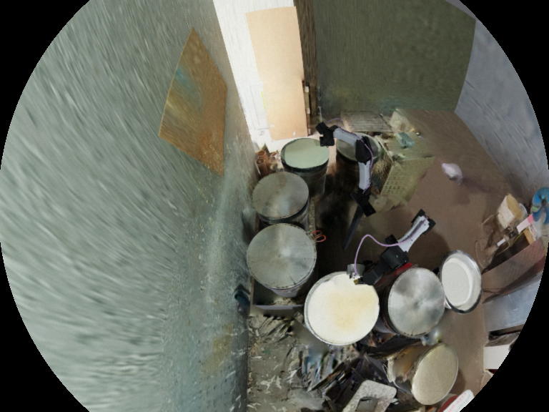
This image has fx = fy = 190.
[request] What distance separates the point at (322, 129) from the camera?
[reply] 1.118 m
[request] Find the depth of the large metal bowl @ (469, 285).
[reply] 0.802 m
[request] Tell me the distance between the large metal bowl @ (469, 285) and the round metal drum @ (425, 298).
[reply] 0.672 m
[request] What's the length of the vector from the thin cream sheet @ (335, 323) to the point at (413, 336)?
[reply] 0.441 m
[request] Need to know how much deeper the point at (393, 241) is than the point at (413, 336).
[reply] 0.389 m
